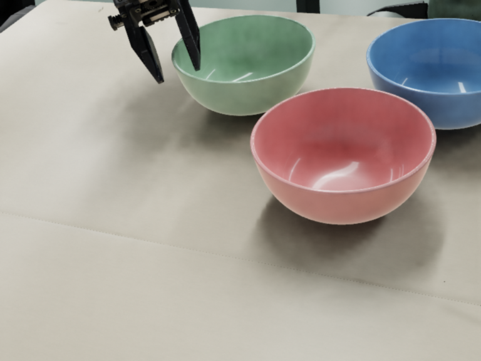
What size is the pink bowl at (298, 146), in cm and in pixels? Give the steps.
True size ~ 12.7 cm
Opposite edges: (253, 155), (431, 155)
Apparent size = 431 - 253 = 178 px
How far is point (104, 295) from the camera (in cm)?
45.2
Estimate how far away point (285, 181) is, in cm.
43.6
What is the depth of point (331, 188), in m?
0.508
